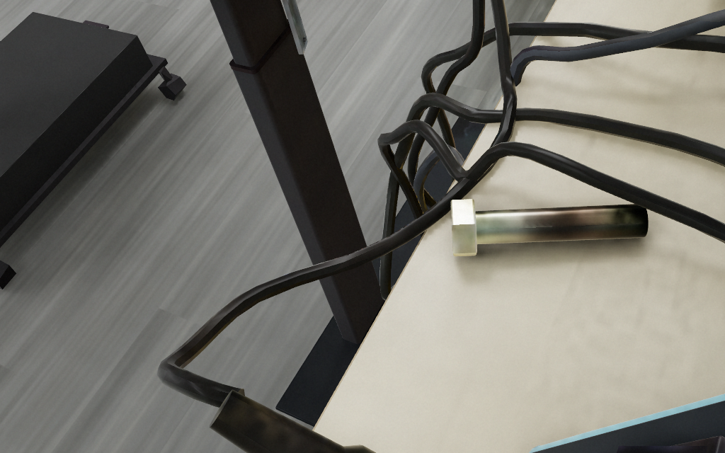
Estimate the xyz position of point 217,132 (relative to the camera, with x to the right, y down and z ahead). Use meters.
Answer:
(-0.325, -0.211, 1.693)

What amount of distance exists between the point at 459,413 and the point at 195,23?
191.5cm

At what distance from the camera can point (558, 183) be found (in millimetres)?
242

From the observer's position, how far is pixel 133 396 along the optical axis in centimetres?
131.5

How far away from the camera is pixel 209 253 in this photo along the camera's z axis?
4.860ft

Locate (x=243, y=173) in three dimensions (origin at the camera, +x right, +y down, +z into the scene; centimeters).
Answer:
(-25.0, -11.3, 159.8)

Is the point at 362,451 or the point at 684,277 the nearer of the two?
the point at 362,451

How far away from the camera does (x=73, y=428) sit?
4.258 ft

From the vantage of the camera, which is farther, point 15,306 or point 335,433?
point 15,306

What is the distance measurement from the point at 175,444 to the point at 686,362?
116.2 cm

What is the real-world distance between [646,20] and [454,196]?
0.355 ft

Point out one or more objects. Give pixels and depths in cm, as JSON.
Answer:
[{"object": "hex bolt", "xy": [509, 228], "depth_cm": 22.0}]

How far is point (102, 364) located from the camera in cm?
136.7

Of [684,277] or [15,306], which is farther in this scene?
[15,306]

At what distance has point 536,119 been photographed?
257 millimetres

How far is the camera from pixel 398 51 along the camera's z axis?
1.75 meters

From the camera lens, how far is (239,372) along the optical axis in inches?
51.34

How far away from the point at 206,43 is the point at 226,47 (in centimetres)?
6.3
